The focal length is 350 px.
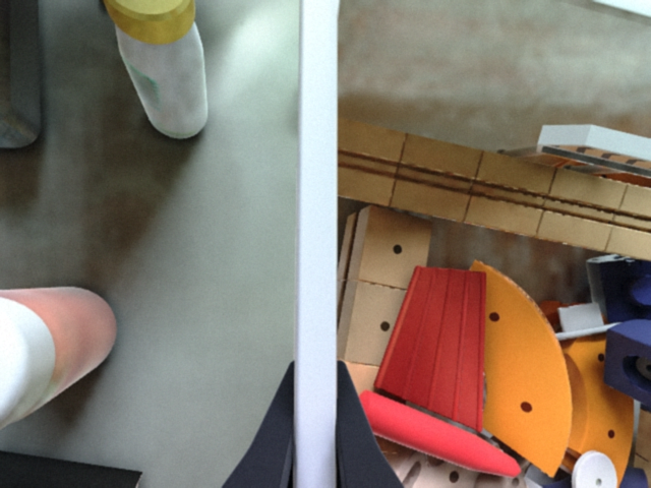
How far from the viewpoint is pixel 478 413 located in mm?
158

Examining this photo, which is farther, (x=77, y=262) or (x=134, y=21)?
(x=77, y=262)

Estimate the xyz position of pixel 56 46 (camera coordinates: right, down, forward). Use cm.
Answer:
(-20.7, -15.3, 27.3)

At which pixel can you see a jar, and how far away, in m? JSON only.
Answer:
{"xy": [61, 310], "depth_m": 0.187}

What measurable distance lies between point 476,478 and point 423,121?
17.3 centimetres

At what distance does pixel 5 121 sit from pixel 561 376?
340 millimetres

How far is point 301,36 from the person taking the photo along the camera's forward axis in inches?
3.36

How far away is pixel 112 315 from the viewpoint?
25.6 centimetres

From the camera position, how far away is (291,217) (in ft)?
1.03

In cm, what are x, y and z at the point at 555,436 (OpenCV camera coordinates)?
(9.7, 8.2, 15.0)

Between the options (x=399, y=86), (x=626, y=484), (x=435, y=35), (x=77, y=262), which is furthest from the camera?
(x=77, y=262)

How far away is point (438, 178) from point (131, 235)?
23.4cm

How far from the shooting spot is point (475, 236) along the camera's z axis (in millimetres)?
216

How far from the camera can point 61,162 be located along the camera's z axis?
26.7 centimetres

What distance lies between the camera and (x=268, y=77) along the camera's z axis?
319 mm

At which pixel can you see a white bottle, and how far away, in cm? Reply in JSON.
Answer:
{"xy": [150, 44], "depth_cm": 17.8}

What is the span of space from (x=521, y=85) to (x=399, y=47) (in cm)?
6.4

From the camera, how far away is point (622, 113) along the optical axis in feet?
0.59

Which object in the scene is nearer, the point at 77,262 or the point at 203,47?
the point at 77,262

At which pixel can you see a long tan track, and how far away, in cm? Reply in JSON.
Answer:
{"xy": [591, 210], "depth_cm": 16.6}
